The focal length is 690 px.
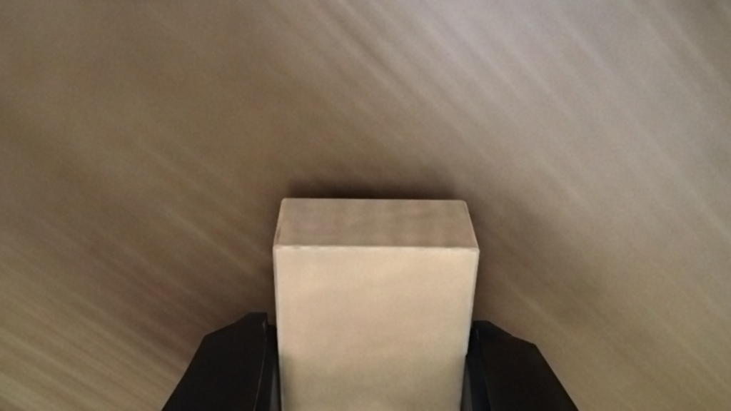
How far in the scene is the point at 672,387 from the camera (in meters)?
0.140

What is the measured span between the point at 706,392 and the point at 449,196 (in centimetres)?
7.1

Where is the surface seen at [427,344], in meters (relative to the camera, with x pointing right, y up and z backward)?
(0.010, -0.022, -0.108)

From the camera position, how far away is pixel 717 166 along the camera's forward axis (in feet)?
0.380

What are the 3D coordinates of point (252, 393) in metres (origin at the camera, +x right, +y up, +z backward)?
(-0.016, -0.027, -0.099)

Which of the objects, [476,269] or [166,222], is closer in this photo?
[476,269]

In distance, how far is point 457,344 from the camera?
4.24 inches

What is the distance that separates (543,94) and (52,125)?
0.080 metres

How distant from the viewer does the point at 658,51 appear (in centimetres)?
10.6

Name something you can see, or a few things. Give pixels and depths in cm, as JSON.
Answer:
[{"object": "wooden block", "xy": [350, 330], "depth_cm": 10.6}]

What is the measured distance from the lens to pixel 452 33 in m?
0.105

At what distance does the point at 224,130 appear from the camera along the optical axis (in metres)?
0.113

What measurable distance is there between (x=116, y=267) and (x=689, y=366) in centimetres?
11.2

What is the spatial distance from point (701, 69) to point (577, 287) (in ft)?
0.144

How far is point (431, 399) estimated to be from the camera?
0.372 ft

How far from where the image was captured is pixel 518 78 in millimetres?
109
